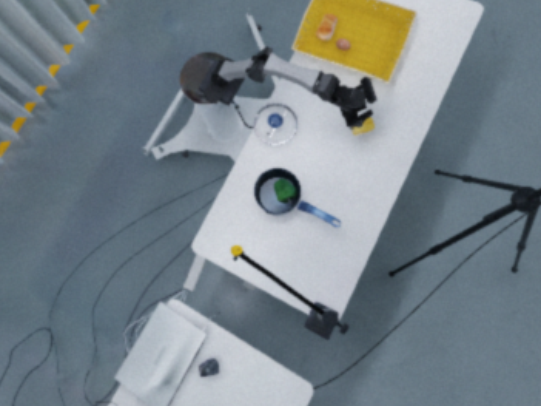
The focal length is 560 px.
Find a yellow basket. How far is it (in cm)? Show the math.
Pixel: (383, 42)
Opposite edges: (305, 13), (405, 48)
Apparent size = √((405 − 305)² + (48 − 13)²) = 106 px
Real size ≈ 41.6 cm
Distance = focal length × real size / apparent size = 560 × 41.6 / 106 = 219.8 cm
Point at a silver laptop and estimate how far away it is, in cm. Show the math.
Pixel: (154, 346)
Opposite edges: (138, 396), (184, 319)
Apparent size = √((184 − 138)² + (396 − 319)²) = 90 px
Real size ≈ 30.8 cm
Distance = focal length × real size / apparent size = 560 × 30.8 / 90 = 191.6 cm
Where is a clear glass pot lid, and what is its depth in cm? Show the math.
Pixel: (282, 122)
Opposite edges: (254, 124), (297, 124)
Apparent size = 297 − 254 = 43 px
Real size ≈ 16.7 cm
Distance = focal length × real size / apparent size = 560 × 16.7 / 43 = 217.5 cm
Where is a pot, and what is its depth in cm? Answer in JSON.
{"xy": [262, 190], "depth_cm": 215.2}
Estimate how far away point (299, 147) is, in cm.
218.5
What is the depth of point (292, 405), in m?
1.928
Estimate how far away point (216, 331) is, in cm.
203.2
